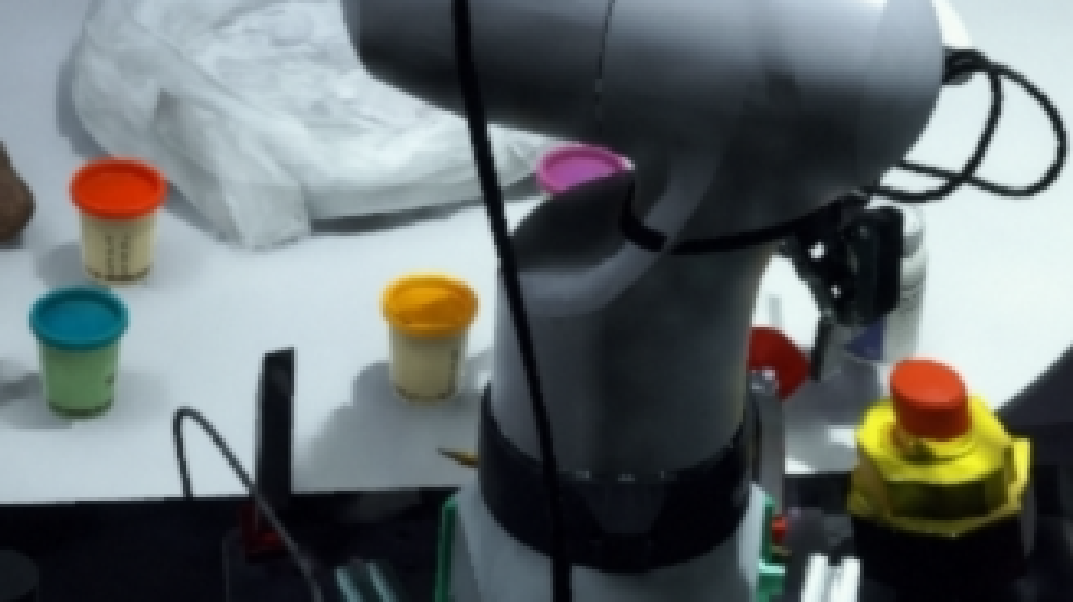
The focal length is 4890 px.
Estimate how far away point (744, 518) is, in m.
2.143
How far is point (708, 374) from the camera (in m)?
2.077
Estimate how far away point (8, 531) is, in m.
2.339
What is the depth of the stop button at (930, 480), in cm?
236.3
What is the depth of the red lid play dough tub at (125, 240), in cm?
261.7
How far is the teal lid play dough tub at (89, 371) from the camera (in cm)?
254.5
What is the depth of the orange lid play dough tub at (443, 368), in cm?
260.8
